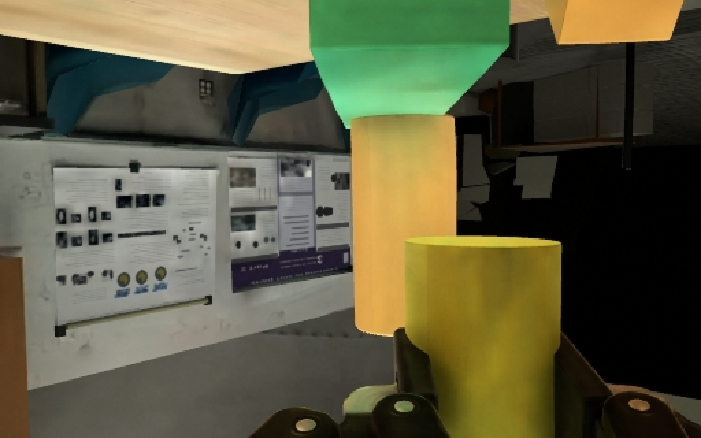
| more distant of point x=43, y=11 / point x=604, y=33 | Point x=43, y=11 |
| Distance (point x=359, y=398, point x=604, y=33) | 15.5 centimetres |
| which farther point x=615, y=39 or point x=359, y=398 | Point x=615, y=39 |
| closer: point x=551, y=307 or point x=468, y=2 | Point x=468, y=2 |
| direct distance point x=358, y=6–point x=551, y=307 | 7.9 centimetres |
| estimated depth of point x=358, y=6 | 11.1 centimetres |
